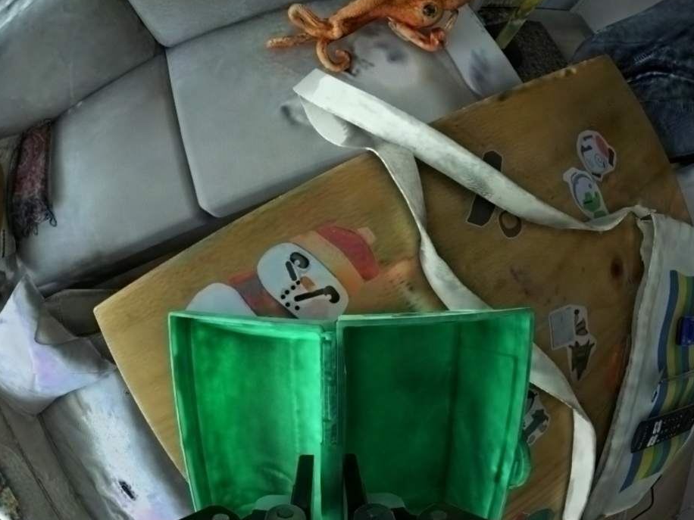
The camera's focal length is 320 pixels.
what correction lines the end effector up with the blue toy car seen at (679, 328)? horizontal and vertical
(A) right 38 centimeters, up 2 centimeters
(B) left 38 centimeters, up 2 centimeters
A
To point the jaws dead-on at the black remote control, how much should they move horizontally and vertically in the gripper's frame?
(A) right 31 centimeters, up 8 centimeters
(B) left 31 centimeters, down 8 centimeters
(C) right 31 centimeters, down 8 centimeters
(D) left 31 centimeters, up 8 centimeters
C
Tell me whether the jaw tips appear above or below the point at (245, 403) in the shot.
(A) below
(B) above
A
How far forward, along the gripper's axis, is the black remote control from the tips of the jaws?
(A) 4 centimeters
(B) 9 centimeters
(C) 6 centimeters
C
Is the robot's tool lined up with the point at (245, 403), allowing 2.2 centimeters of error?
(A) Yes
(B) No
B
